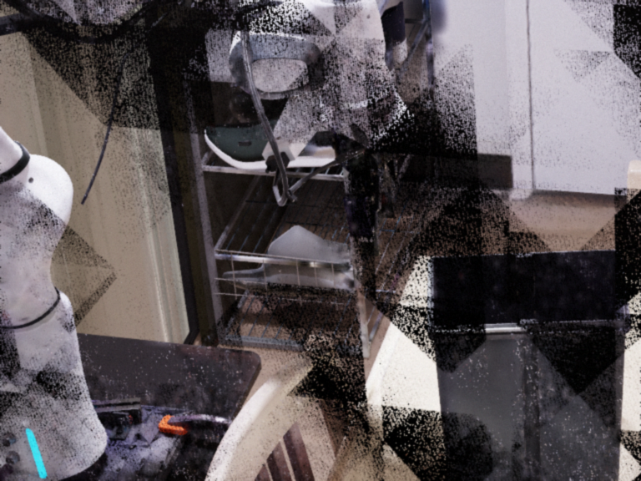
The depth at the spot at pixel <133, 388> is 297 cm.
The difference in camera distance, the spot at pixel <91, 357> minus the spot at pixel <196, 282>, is -116 cm.
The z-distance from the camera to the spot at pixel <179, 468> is 282 cm.
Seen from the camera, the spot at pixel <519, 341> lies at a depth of 237 cm.
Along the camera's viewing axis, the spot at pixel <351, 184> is 107 cm out.
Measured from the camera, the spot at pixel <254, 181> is 444 cm away.
